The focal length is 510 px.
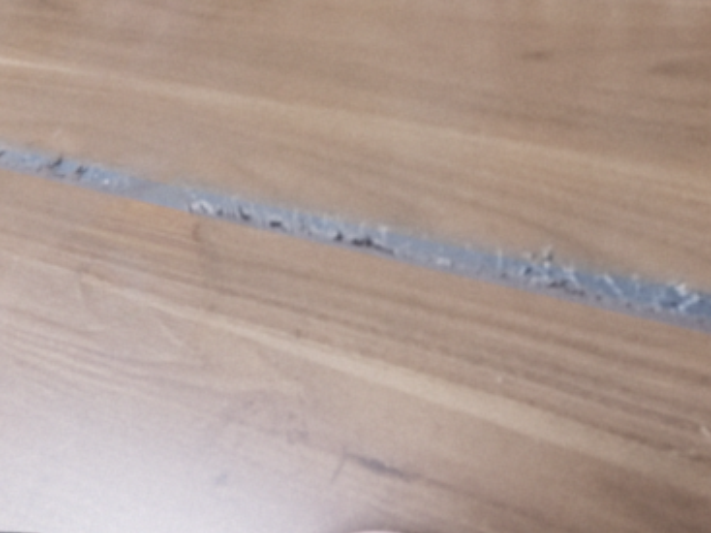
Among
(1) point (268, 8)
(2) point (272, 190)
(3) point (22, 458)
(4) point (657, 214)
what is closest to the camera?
(3) point (22, 458)

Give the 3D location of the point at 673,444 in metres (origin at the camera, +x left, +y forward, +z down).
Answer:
(-0.135, 0.228, 0.076)

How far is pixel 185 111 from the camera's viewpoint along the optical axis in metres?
0.38

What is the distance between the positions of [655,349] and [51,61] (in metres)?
0.51

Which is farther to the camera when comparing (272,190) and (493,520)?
(272,190)

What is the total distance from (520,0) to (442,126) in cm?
14.1

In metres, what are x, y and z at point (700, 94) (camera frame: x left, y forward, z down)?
(-0.210, 0.325, -0.106)

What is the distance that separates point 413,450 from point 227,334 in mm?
116

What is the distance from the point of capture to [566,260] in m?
0.28

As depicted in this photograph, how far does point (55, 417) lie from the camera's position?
26.4 cm

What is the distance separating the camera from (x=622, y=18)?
36.9 cm

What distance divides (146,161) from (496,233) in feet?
0.81

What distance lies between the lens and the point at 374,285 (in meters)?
0.28

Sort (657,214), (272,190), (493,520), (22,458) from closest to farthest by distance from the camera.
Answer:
(493,520) → (22,458) → (657,214) → (272,190)

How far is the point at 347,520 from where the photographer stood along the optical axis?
0.23 m

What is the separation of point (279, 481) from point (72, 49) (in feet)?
1.39

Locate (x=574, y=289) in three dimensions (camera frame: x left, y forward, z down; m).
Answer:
(-0.111, 0.269, 0.012)

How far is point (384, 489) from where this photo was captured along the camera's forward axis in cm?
23.0

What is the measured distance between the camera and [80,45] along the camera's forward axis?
442 millimetres

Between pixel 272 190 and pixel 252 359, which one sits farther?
pixel 272 190

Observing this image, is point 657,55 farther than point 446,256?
Yes

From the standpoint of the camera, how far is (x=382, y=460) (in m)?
0.24

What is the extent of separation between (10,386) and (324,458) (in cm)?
18.6
